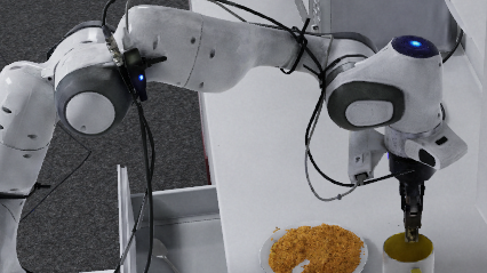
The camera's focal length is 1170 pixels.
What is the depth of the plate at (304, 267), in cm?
202.6
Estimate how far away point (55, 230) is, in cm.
368.2
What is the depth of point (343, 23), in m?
2.48
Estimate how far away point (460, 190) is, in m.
2.18
